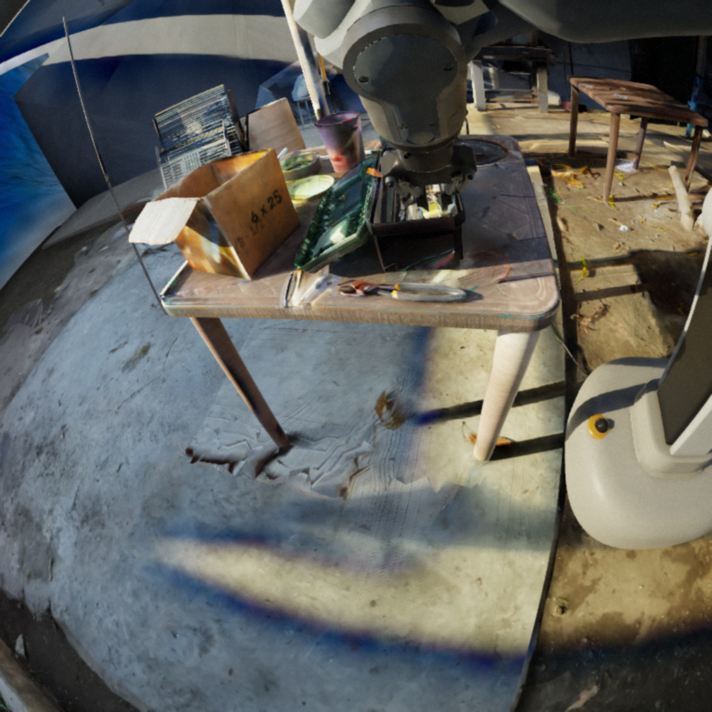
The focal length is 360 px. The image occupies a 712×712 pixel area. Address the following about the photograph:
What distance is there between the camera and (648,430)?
0.659 m

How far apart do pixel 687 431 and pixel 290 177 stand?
1149mm

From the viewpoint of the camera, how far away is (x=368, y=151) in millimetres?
929

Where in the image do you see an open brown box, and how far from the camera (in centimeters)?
(217, 220), 54.3 centimeters

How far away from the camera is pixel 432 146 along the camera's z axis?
0.232 meters

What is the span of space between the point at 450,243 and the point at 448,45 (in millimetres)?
409

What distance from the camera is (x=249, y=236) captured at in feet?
2.028

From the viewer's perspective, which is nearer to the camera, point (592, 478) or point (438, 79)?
point (438, 79)

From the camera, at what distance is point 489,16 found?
0.368 feet

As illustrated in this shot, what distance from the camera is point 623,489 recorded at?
658 mm

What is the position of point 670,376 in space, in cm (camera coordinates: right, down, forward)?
(72.4, 4.8, 61.5)

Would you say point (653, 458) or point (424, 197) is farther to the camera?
point (653, 458)

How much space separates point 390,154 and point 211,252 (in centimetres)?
44.9

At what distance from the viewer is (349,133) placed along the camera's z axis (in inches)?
30.68

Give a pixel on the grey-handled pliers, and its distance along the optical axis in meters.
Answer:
(370,288), 0.544 meters

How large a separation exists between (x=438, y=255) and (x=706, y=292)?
0.511 metres

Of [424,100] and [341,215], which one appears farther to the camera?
[341,215]

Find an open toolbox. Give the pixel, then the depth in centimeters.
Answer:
(401, 242), 51.9 centimeters

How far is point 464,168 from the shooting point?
29.9cm

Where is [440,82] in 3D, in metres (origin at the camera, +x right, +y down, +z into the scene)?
(0.040, -0.129, 0.134)
